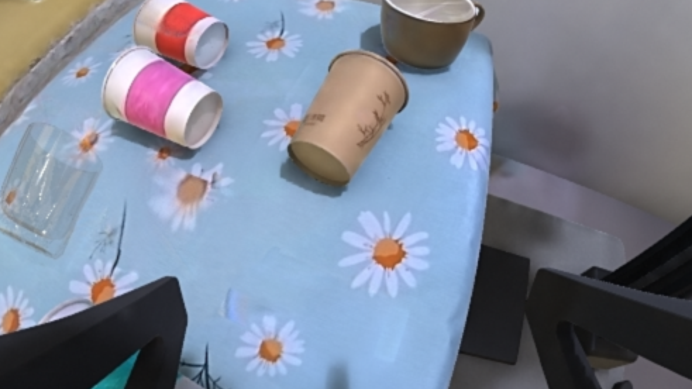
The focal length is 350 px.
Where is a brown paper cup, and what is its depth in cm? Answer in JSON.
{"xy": [340, 144], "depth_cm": 23.8}
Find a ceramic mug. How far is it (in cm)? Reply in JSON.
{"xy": [426, 40], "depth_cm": 32.2}
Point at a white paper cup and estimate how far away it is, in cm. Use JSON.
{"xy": [202, 47], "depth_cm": 33.9}
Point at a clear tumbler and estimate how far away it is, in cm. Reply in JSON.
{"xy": [58, 167], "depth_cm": 21.2}
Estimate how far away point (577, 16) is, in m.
0.553
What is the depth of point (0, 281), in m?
0.213
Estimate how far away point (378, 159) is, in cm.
29.4
